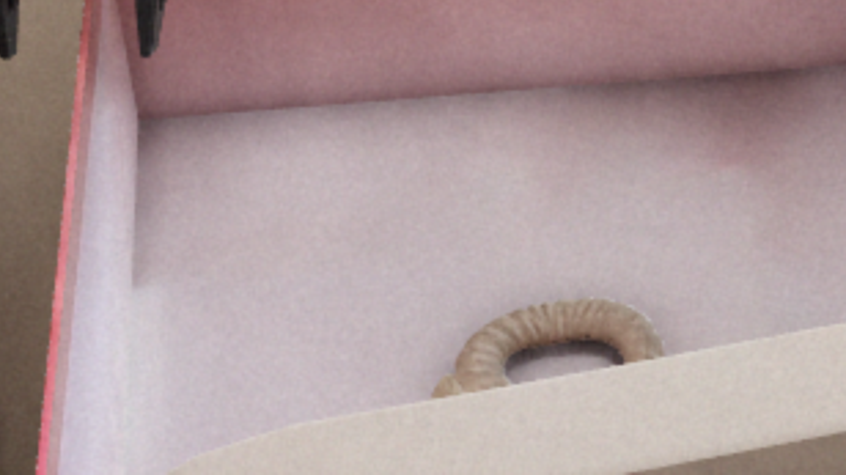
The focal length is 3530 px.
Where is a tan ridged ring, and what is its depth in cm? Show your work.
Pixel: (490, 372)
Edges: (456, 357), (650, 321)
Size in the image = sqrt((650 - 456)^2 + (357 - 321)^2) = 197 px
Real size ≈ 6.8 cm
Depth = focal length * real size / size in the image = 3530 * 6.8 / 197 = 121.8 cm
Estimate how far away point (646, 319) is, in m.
1.214
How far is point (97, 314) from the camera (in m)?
1.151
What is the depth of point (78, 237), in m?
1.132
